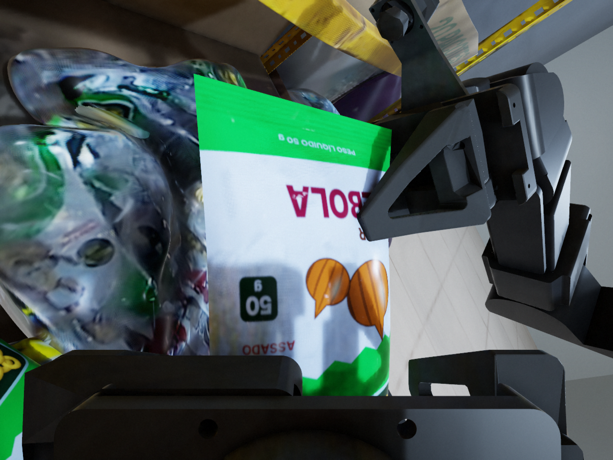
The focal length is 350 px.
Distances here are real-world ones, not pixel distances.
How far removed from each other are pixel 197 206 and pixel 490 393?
378mm

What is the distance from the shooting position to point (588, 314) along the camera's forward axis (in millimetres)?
445

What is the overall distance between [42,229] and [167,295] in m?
0.13

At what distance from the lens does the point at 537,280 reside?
36.7cm

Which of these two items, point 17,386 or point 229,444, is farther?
point 17,386

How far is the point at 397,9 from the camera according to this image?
0.617ft

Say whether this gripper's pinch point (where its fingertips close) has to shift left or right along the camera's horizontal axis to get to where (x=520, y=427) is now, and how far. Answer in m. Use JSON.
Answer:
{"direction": "right", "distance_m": 0.043}

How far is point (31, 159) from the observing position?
252mm

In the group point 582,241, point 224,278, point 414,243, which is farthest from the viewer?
point 414,243

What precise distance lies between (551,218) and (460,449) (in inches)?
11.44

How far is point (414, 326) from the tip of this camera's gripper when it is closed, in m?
1.42

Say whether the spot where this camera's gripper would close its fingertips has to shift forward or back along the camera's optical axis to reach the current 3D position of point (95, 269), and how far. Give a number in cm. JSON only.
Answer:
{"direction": "forward", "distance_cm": 11.9}

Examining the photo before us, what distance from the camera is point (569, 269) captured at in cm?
35.8

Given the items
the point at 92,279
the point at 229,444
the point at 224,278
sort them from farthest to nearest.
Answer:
the point at 92,279 → the point at 224,278 → the point at 229,444

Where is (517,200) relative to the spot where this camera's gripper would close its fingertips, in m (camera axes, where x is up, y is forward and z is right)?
(0.087, 0.025, 0.118)

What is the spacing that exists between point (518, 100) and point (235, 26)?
66.2 cm

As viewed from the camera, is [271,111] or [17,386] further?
[17,386]

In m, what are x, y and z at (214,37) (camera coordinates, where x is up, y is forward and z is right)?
(0.379, 0.691, -0.181)

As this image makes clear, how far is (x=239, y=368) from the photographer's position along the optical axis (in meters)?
0.09

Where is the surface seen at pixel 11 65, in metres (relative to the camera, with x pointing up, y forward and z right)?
(0.136, 0.290, -0.244)

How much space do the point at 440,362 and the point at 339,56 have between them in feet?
3.73

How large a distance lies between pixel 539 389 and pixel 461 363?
0.076 feet

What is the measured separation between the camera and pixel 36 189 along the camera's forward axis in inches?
10.10

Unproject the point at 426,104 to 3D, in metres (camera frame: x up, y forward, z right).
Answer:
(0.080, 0.222, 0.076)

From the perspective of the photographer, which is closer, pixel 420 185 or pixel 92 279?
pixel 420 185

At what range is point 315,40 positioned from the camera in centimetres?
94.5

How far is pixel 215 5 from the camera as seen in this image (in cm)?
61.9
